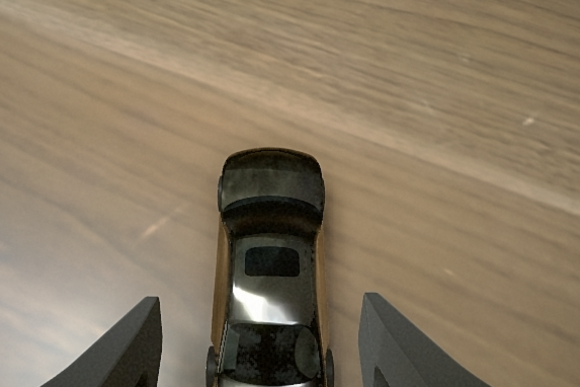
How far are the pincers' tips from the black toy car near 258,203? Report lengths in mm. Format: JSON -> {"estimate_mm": 32}
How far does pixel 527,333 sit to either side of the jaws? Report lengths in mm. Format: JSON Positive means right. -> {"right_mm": 69}
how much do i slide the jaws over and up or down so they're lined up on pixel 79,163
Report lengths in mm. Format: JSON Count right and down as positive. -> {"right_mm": -56, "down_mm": -10}
